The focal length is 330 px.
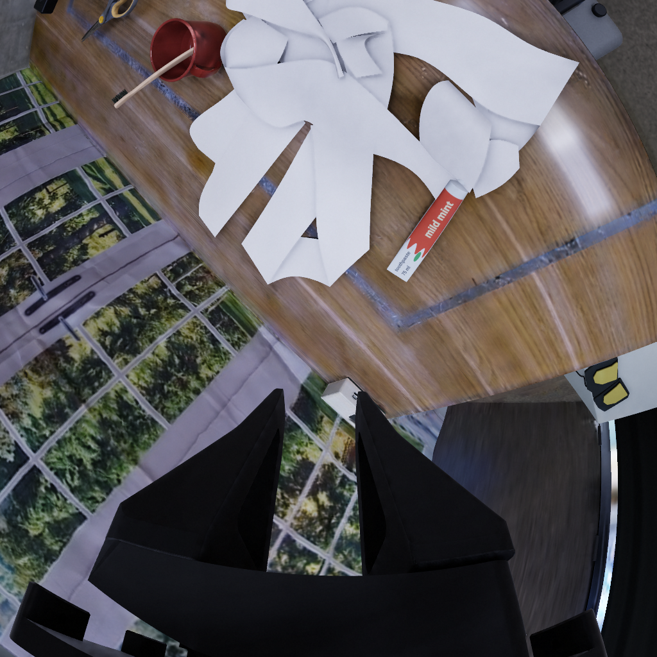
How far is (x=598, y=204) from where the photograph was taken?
0.938 ft

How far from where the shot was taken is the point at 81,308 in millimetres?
456

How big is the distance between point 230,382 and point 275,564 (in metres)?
0.353

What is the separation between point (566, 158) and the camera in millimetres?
275

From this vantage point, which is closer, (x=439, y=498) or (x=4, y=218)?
(x=439, y=498)

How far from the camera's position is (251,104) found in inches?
14.30

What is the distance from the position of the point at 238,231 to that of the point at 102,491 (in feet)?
1.625

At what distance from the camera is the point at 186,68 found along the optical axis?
14.21 inches

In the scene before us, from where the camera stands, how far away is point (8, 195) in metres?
0.409

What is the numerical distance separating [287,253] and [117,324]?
32.0 cm

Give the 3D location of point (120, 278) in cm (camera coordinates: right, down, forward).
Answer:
(-38.6, -9.4, 52.8)

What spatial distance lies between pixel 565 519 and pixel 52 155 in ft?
7.117

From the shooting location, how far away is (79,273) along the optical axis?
0.477m

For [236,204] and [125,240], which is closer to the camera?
[236,204]

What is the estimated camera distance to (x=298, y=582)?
0.126 feet

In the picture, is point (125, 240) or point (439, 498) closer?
point (439, 498)

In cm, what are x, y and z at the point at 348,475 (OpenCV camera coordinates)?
(4.5, 33.7, 70.6)
